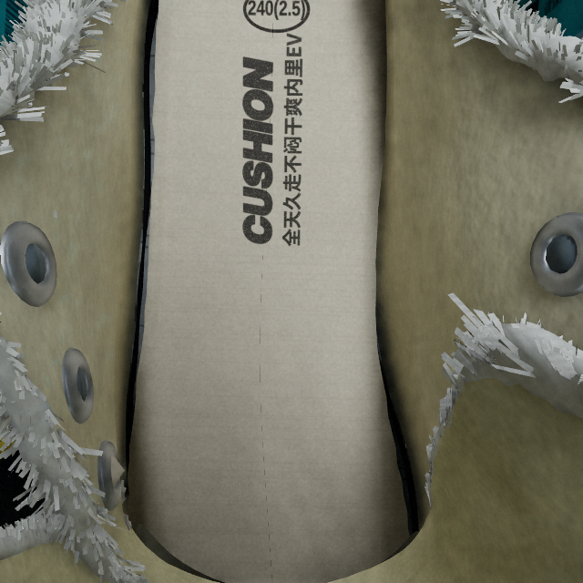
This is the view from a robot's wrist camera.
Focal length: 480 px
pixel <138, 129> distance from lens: 5.1 inches
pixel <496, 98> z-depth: 3.0 inches
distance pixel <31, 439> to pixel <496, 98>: 3.2 inches
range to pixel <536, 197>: 2.7 inches
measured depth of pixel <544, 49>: 2.6 inches
